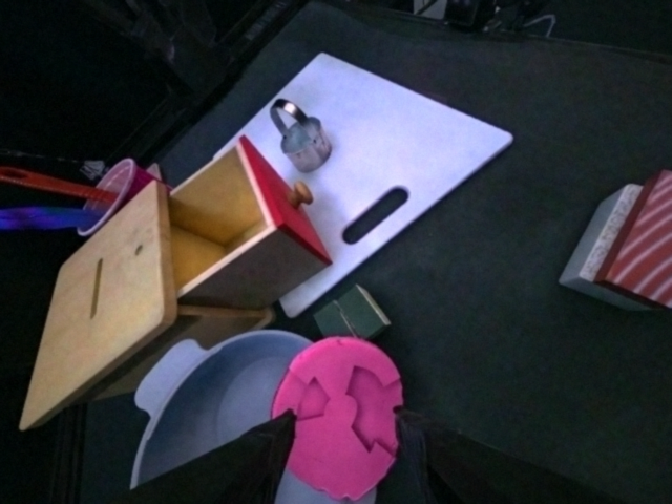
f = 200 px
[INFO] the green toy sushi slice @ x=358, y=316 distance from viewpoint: 145 mm.
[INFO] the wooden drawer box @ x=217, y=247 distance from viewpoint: 253 mm.
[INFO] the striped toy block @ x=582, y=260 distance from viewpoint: 123 mm.
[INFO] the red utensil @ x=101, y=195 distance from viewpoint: 234 mm.
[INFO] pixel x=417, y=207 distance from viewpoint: 188 mm.
